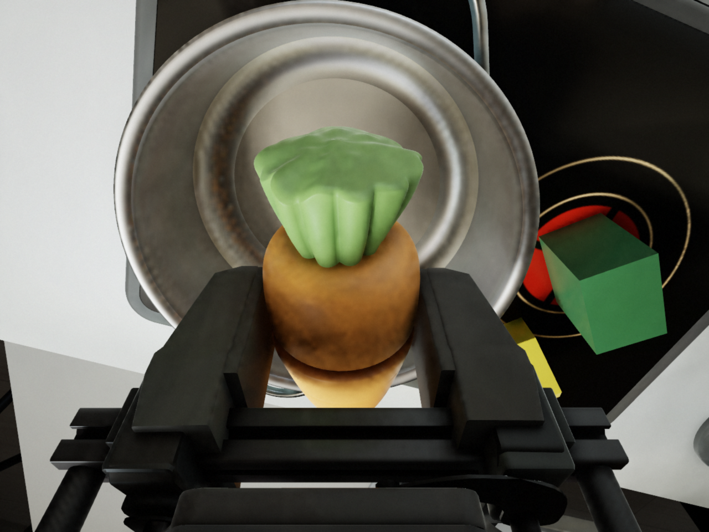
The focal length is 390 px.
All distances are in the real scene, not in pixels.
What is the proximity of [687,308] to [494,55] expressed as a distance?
154 millimetres

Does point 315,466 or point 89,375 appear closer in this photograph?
point 315,466

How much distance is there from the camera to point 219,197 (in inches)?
6.29

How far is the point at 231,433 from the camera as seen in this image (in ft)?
0.237

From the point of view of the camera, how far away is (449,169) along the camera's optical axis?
0.504ft

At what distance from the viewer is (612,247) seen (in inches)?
5.62

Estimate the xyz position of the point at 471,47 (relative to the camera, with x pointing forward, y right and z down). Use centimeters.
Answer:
(13.4, 4.0, -7.5)

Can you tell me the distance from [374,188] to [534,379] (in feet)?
0.143

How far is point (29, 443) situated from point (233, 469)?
55.0 cm

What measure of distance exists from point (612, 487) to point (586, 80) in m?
0.133

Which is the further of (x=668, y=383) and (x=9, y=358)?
(x=9, y=358)

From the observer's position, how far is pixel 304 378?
9.0 cm

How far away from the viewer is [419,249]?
172mm

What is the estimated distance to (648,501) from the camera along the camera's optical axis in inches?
48.37

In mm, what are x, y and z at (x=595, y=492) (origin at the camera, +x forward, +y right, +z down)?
(65, 40, 38)

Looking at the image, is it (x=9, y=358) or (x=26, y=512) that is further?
(x=26, y=512)

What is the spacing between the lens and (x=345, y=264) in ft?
0.250
